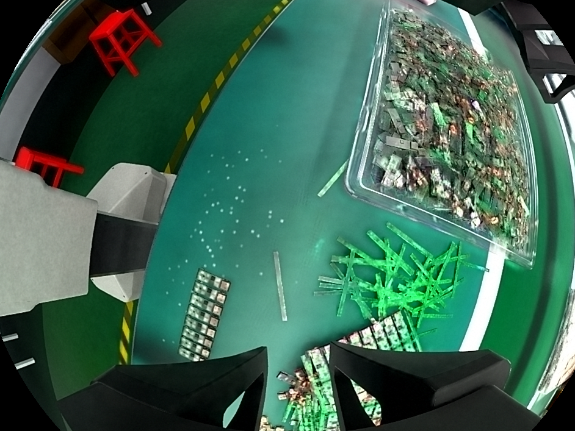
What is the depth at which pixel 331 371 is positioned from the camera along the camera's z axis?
78mm

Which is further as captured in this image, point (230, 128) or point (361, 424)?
point (230, 128)

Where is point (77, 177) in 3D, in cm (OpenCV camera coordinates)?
(-144.2, -26.4, 99.5)

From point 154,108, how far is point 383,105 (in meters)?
1.351

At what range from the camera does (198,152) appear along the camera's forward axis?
0.198 meters

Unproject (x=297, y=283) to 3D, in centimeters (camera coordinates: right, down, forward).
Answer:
(0.8, 5.8, 18.2)

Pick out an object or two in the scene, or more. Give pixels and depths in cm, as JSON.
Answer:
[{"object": "green circuit board panel", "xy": [407, 347], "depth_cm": 15.8}, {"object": "clear plastic tray", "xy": [356, 186], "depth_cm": 16.4}, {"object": "thin flat strip", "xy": [282, 311], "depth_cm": 17.7}]

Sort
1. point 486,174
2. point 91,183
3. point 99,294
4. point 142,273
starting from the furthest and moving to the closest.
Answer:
point 91,183 → point 99,294 → point 142,273 → point 486,174

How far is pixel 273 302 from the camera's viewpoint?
0.179m

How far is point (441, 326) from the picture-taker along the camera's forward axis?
0.174 metres

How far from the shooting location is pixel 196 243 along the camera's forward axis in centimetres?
18.6

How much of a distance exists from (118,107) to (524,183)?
6.169 feet

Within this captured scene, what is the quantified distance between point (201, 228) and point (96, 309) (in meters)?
1.399

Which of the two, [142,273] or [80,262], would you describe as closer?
[80,262]

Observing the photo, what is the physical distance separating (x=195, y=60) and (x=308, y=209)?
1499 mm

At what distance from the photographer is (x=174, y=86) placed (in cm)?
106.9

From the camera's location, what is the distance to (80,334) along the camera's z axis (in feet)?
2.790

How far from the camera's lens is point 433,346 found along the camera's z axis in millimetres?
171
